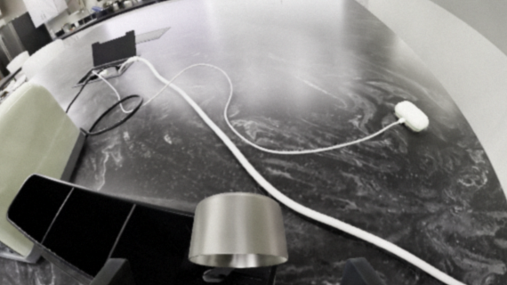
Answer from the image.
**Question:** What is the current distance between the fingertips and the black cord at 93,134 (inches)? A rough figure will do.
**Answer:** 16 inches

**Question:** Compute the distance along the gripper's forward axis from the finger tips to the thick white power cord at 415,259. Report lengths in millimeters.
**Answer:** 71 millimeters

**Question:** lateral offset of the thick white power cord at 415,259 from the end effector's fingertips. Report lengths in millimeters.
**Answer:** 176 millimeters right

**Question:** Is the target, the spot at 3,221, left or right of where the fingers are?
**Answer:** left

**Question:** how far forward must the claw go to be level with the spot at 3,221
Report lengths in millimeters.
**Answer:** 89 millimeters

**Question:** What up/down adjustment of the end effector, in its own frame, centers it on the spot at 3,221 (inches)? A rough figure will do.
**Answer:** 2 inches down

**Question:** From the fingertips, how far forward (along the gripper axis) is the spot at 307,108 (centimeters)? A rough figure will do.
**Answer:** 28 centimeters

